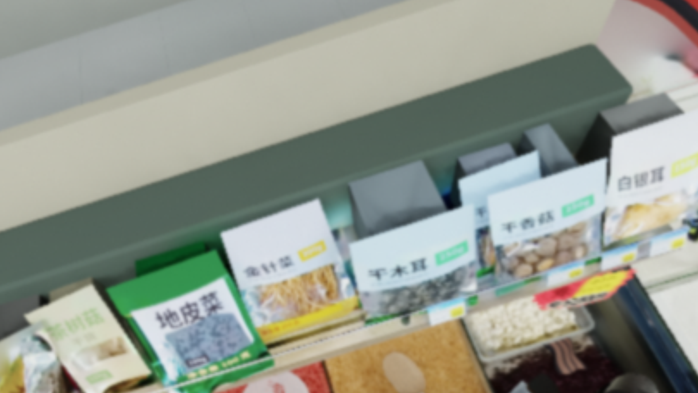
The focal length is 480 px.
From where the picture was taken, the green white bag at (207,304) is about 849 millimetres away.
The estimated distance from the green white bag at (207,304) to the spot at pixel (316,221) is 252 millimetres.
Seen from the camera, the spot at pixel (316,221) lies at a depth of 904 millimetres.
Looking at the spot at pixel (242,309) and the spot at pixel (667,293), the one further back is the spot at pixel (667,293).
